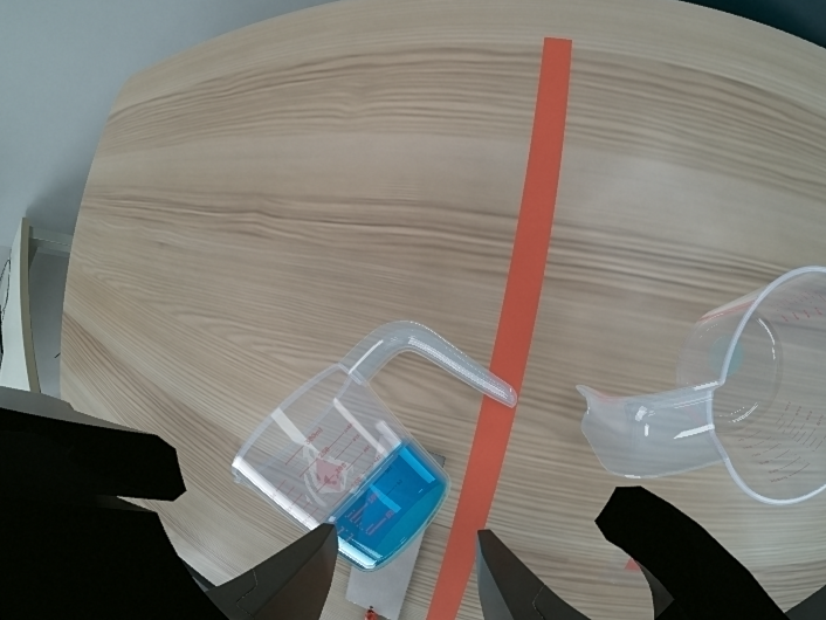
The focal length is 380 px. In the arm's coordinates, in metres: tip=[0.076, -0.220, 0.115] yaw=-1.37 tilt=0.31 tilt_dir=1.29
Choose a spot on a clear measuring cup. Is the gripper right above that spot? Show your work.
Clear measuring cup: pixel (339, 462)
Where the gripper would land: (477, 441)
Error right in the image ≈ -0.045 m
Error up in the image ≈ 0.008 m (measured parallel to the ground, though from here the point appears below the landing spot)
Image right, in the arm's axes = (cos(yaw), sin(yaw)) = (cos(-1.37), sin(-1.37)) = (0.199, -0.980)
Image up, in the arm's axes = (-sin(yaw), cos(yaw)) = (0.980, 0.199)
Move = error right × image right + error up × image up = -0.045 × (0.199, -0.980) + 0.008 × (0.980, 0.199) = (-0.001, 0.046) m
Target = tip + move = (0.076, -0.220) + (-0.001, 0.046) = (0.075, -0.174) m
Length of the move = √((-0.001)² + 0.046²) = 0.046 m
Lined up (within 0.02 m)? 0.046 ≥ 0.02, so no
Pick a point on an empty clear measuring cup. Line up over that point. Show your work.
Empty clear measuring cup: pixel (805, 370)
Where the gripper would land: (477, 441)
Error right in the image ≈ 0.186 m
Error up in the image ≈ 0.038 m
Image right, in the arm's axes = (cos(yaw), sin(yaw)) = (cos(-1.37), sin(-1.37)) = (0.199, -0.980)
Image up, in the arm's axes = (-sin(yaw), cos(yaw)) = (0.980, 0.199)
Move = error right × image right + error up × image up = 0.186 × (0.199, -0.980) + 0.038 × (0.980, 0.199) = (0.074, -0.175) m
Target = tip + move = (0.076, -0.220) + (0.074, -0.175) = (0.150, -0.395) m
Length of the move = √(0.074² + (-0.175)²) = 0.190 m
Lined up to begin with (within 0.02 m)? 0.190 ≥ 0.02, so no
